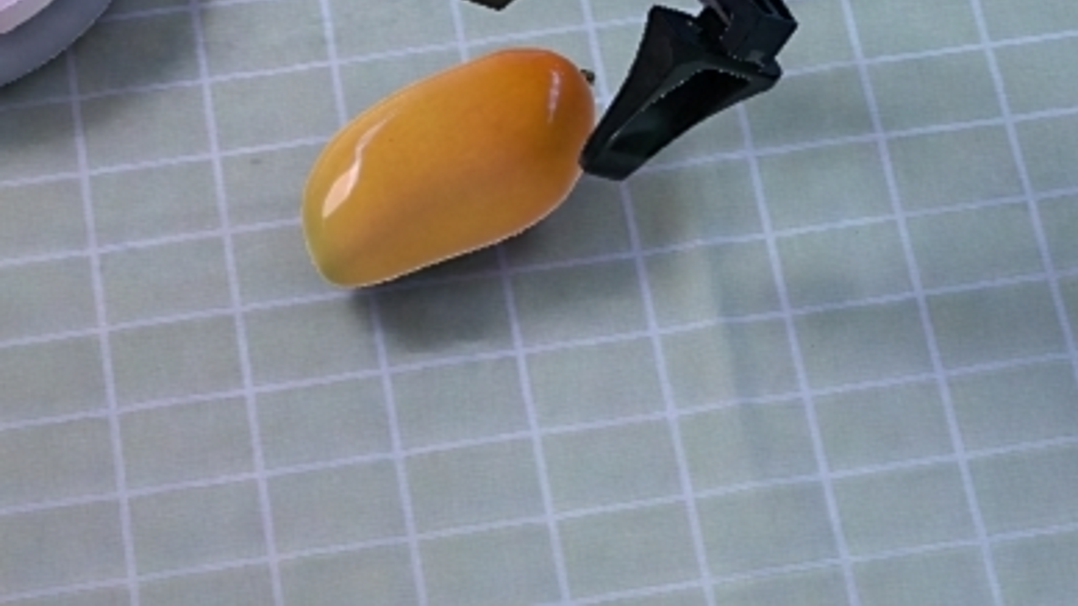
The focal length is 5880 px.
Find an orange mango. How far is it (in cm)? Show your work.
Pixel: (362, 201)
Edges: (303, 219), (597, 108)
Size in pixels = √((597 − 303)² + (219 − 108)²) = 314 px
Real size ≈ 11.3 cm
Distance from the camera = focal length × real size ÷ size in pixels = 5880 × 11.3 ÷ 314 = 211.6 cm
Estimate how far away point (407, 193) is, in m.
2.054
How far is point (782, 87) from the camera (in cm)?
215.3
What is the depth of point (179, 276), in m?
2.089
